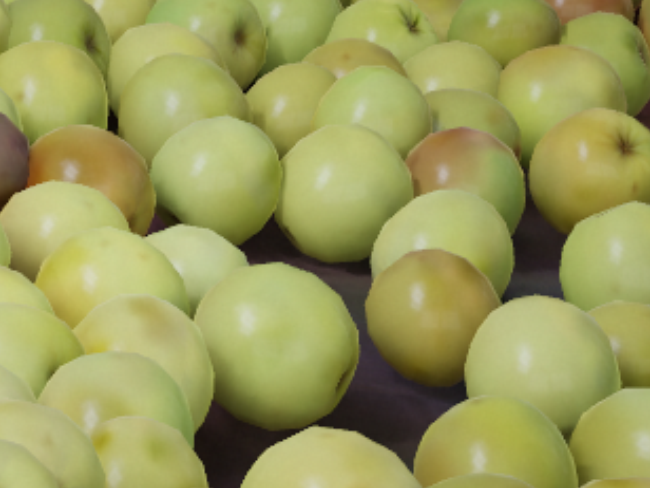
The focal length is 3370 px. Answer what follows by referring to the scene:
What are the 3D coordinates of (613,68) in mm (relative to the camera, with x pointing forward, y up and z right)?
(952, 50, 82)

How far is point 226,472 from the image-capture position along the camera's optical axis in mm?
731

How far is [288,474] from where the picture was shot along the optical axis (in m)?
0.66

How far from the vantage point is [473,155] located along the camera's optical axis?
0.87m

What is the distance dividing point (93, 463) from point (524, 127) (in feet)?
1.11

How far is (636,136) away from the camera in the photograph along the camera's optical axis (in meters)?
0.90

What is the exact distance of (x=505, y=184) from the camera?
86.8 cm

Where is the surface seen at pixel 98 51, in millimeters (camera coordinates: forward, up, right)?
(922, 52, -62)

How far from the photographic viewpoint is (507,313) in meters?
0.76

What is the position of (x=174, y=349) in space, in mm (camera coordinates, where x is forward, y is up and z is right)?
(716, -22, -32)

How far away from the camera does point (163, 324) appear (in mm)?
719

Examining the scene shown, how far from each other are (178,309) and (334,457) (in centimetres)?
8.1

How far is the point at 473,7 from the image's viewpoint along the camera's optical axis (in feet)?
3.20

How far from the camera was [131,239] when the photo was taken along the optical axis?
757mm
